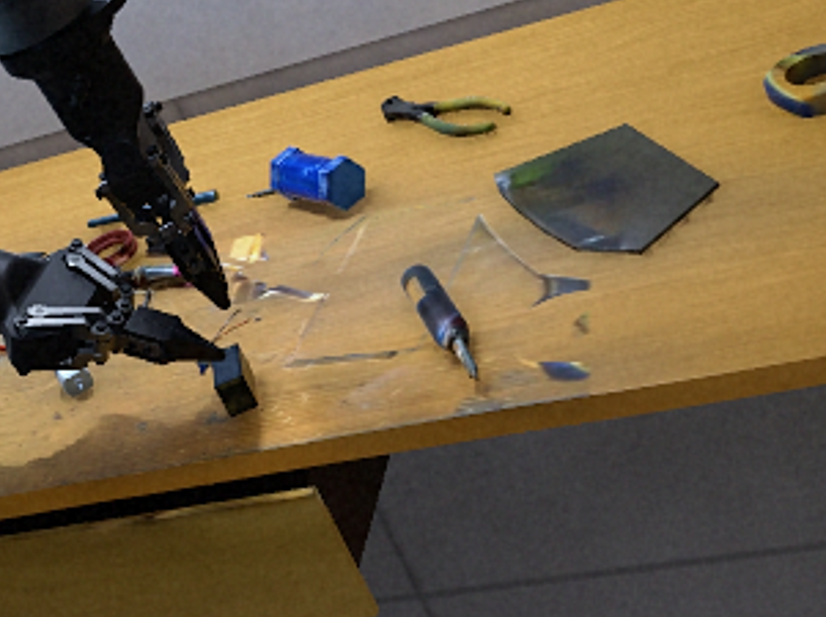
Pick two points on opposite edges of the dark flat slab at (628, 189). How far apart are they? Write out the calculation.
Real size: about 10.1 cm
Edge pixels: (535, 226), (693, 165)
Size in the image = sqrt((693 - 535)^2 + (226 - 165)^2) = 169 px
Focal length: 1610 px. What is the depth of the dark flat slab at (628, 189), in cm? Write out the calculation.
Depth = focal length * real size / size in the image = 1610 * 10.1 / 169 = 96.2 cm
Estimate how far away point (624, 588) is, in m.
1.57
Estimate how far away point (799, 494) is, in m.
1.45
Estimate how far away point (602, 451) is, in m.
1.48
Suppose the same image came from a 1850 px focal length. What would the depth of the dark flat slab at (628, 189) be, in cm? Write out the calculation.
Depth = focal length * real size / size in the image = 1850 * 10.1 / 169 = 110.6 cm
